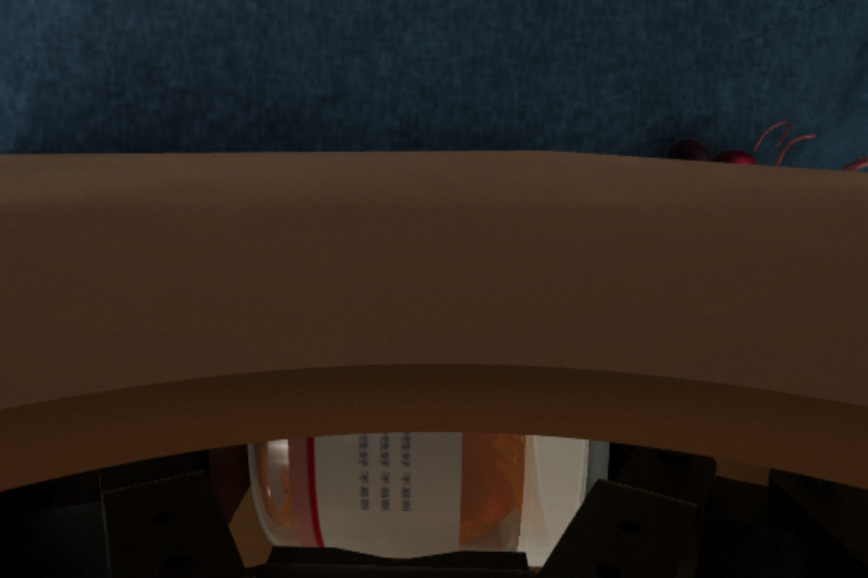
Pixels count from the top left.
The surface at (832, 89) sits twenty-five centimetres from the gripper's fingertips.
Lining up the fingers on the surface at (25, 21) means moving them fifteen centimetres to the left and ten centimetres up.
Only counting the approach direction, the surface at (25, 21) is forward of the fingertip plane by eleven centimetres.
